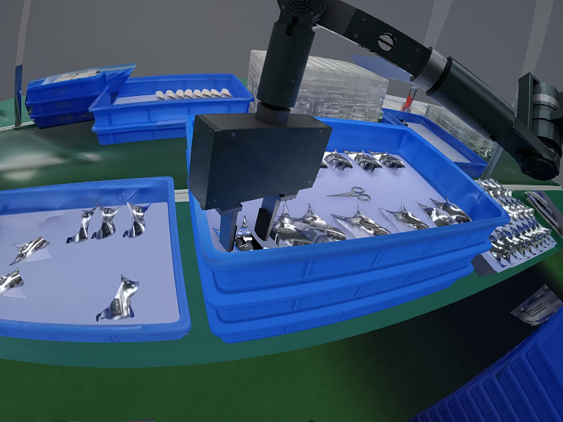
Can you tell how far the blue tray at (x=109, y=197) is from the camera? 22.9 inches
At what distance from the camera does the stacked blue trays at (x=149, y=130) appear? 33.7 inches
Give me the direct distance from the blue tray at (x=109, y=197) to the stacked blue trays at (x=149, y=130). 14.4 inches
